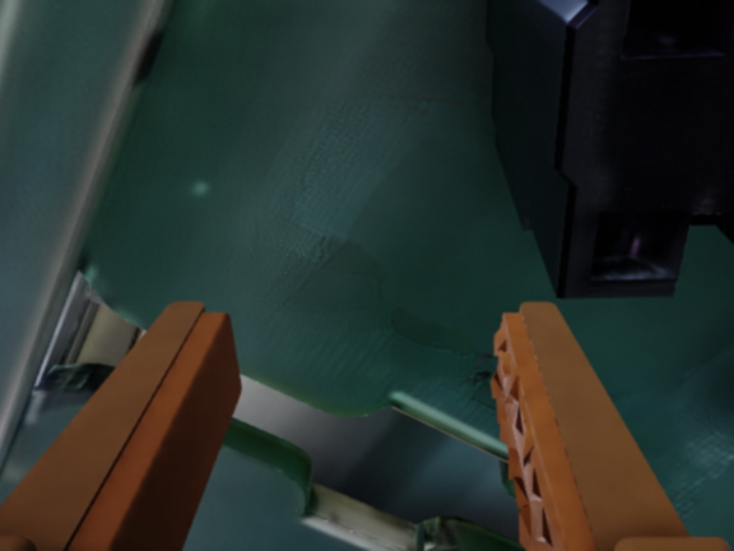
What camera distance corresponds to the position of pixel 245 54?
8.46 inches

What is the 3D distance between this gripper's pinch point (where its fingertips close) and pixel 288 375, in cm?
22.5

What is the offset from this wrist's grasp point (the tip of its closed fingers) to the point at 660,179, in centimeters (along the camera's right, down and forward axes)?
(5.0, -2.6, 2.3)

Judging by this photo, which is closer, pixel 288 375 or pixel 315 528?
pixel 288 375

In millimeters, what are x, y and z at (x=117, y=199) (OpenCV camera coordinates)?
(-102, -31, 250)

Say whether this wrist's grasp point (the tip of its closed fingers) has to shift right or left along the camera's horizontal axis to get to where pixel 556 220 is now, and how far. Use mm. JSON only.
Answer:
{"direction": "right", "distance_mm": 37}

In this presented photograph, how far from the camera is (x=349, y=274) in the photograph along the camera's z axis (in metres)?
0.260

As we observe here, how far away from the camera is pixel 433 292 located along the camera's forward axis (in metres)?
0.261

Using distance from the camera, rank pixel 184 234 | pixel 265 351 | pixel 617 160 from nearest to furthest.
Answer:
pixel 617 160
pixel 184 234
pixel 265 351

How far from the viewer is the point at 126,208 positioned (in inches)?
9.90

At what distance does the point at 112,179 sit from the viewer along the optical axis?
24.5cm

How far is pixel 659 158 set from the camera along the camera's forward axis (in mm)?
95

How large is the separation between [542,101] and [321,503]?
1.003ft

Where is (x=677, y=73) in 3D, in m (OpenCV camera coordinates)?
(0.048, -0.031, 0.088)

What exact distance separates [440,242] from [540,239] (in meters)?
0.121

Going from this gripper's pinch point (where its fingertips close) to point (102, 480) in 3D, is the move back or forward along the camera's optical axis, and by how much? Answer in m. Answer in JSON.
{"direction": "back", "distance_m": 0.025}

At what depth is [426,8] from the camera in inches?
7.94

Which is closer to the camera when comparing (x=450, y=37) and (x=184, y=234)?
(x=450, y=37)

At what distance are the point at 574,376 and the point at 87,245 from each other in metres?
0.250

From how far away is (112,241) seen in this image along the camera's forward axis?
10.25 inches

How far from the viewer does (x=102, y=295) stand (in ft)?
0.904

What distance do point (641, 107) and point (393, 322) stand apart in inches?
7.44

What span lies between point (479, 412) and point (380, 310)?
79mm

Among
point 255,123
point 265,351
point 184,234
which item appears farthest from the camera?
point 265,351

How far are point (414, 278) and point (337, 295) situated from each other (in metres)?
0.036

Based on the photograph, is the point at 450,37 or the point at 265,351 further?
the point at 265,351

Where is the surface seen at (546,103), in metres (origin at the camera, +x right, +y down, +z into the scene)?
(0.032, -0.031, 0.104)
